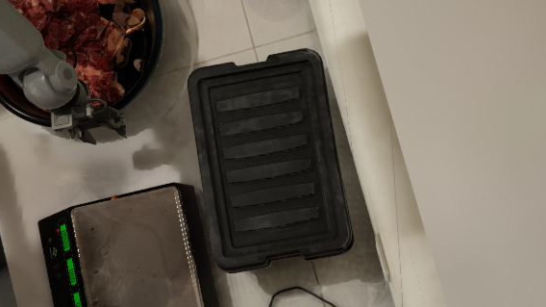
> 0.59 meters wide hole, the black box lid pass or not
Yes.
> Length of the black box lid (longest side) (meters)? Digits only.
0.4
